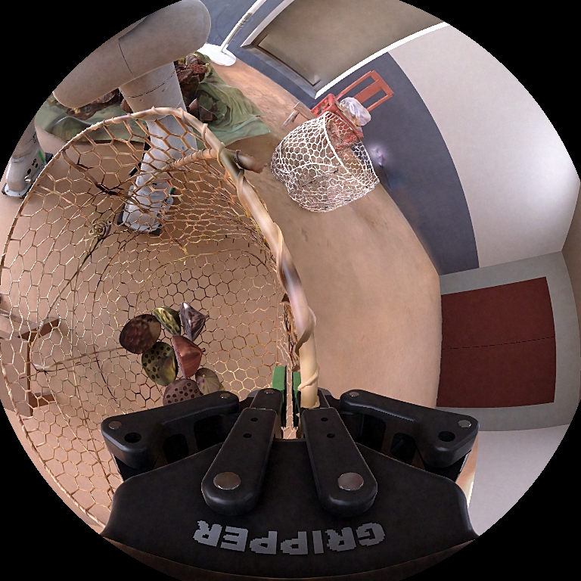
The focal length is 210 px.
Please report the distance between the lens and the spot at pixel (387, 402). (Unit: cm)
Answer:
6.9cm.
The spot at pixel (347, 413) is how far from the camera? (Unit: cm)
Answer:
7.5cm.
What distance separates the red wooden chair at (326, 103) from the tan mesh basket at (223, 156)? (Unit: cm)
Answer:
191.3cm.
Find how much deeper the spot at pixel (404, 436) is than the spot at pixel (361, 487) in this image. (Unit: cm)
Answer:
3.8cm.
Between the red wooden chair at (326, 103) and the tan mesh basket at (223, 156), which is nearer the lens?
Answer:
The tan mesh basket.
